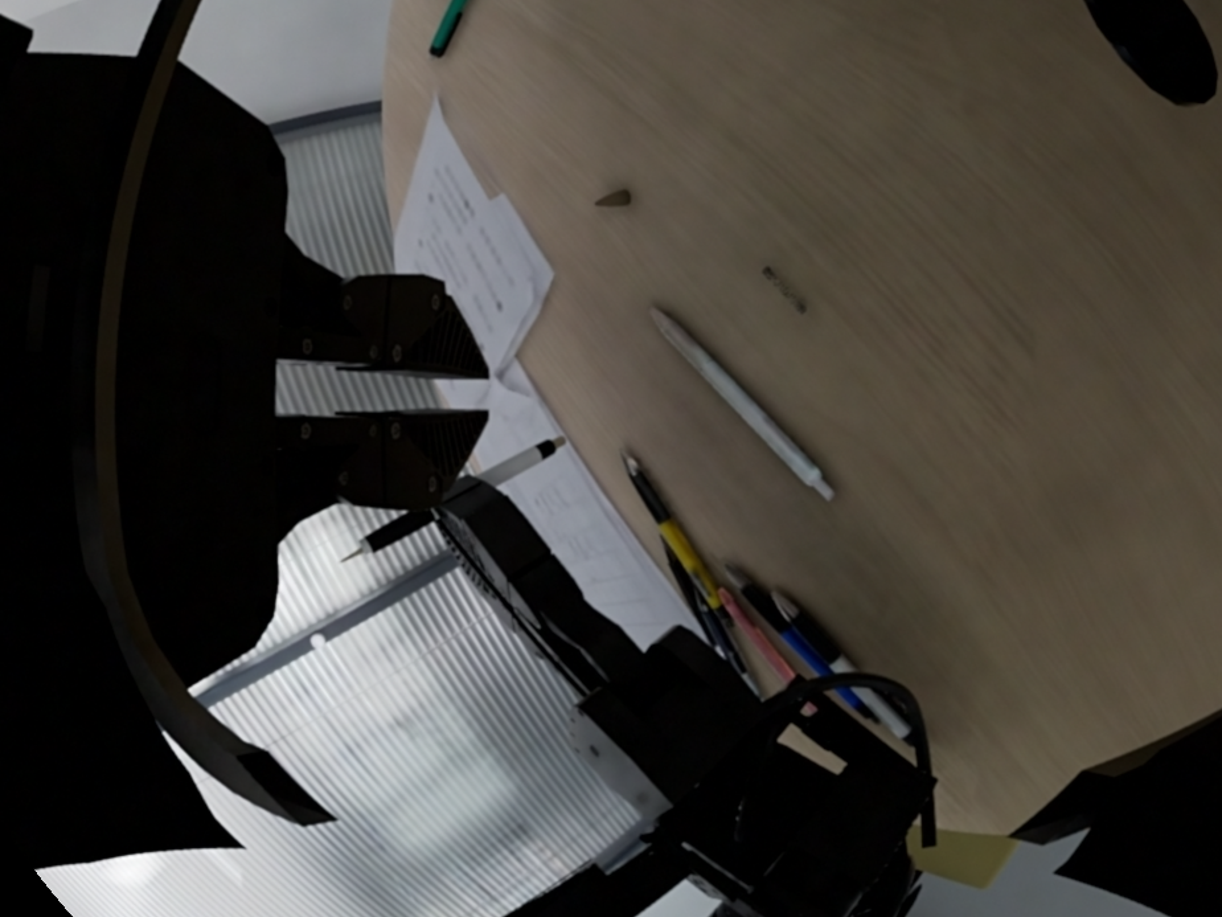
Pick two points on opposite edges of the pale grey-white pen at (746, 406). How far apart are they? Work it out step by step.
Actual size ~ 13.7 cm
Edges: (649, 305), (832, 497)
Size in the image = sqrt((832 - 649)**2 + (497 - 305)**2) = 265 px
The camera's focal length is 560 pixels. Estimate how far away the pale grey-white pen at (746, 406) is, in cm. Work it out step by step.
Distance = focal length * actual size / size in the image = 560 * 13.7 / 265 = 29.0 cm
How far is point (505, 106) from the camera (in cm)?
32.8
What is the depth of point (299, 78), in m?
0.84
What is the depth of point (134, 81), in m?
0.01
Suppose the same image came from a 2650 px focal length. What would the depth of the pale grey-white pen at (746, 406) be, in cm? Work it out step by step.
Distance = focal length * actual size / size in the image = 2650 * 13.7 / 265 = 137.0 cm
